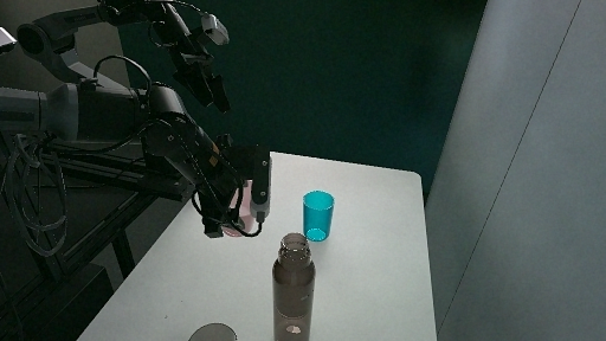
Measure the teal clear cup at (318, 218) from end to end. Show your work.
True span ≈ 11.3 cm
Edges: (318, 190), (318, 241)
Span in the image = 241 - 190 = 51 px
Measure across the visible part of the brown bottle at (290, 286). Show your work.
True span ≈ 6.3 cm
Edges: (272, 286), (314, 286)
Span in the image = 314 - 272 = 42 px
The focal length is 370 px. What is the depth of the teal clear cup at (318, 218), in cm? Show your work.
Distance = focal length · true span / span in the image = 370 · 11.3 / 51 = 82.0 cm
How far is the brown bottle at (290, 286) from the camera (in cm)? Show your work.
Distance = focal length · true span / span in the image = 370 · 6.3 / 42 = 55.5 cm
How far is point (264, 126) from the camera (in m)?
2.417
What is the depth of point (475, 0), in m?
1.735
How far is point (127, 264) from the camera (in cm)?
109.0
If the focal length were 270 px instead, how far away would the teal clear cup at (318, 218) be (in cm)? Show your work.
Distance = focal length · true span / span in the image = 270 · 11.3 / 51 = 59.8 cm
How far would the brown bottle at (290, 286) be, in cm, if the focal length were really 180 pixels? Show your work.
Distance = focal length · true span / span in the image = 180 · 6.3 / 42 = 27.0 cm
